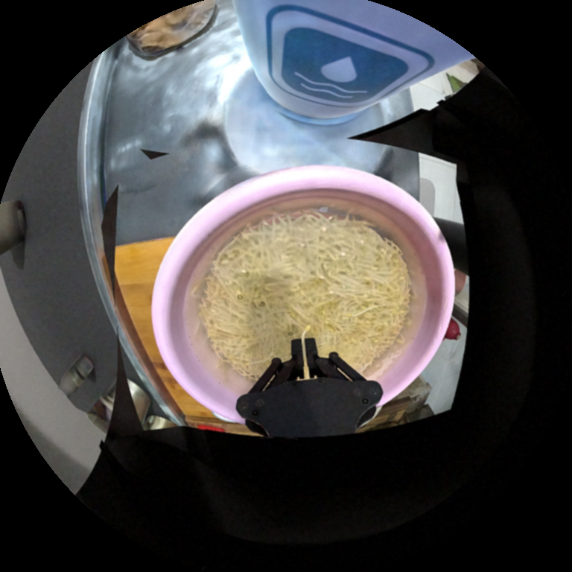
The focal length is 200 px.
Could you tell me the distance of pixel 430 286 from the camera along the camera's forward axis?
20.1 cm

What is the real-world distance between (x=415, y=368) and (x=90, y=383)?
2.523 ft

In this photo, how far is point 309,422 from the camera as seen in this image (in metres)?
0.094

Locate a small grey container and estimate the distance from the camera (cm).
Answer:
(77,369), 26.1 cm

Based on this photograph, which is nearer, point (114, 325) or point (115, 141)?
point (115, 141)

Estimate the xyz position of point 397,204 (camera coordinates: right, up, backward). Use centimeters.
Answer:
(8.8, 6.5, -13.7)

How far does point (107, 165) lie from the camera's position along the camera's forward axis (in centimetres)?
20.5

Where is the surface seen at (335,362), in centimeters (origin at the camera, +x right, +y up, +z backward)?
(3.5, -5.4, -13.6)

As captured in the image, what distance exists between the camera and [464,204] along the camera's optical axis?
0.017 meters

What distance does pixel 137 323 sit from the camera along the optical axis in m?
0.301

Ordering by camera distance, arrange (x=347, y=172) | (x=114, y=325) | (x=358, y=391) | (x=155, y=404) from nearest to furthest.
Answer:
(x=358, y=391) → (x=347, y=172) → (x=114, y=325) → (x=155, y=404)

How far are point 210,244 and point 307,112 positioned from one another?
199mm

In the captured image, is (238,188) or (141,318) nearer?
(238,188)

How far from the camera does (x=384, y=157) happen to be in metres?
0.239

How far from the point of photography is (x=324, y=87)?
114mm

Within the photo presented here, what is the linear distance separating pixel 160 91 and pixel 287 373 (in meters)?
0.411

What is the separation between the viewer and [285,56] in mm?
83

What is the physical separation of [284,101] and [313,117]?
5.5cm
